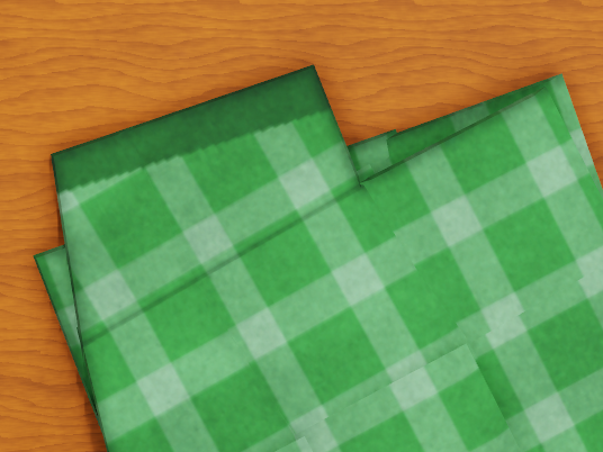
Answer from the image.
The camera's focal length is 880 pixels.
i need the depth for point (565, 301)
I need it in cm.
32.7 centimetres
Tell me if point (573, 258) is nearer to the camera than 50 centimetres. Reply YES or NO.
YES
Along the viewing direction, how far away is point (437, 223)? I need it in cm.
32.4 centimetres
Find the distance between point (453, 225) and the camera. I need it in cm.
32.5 centimetres
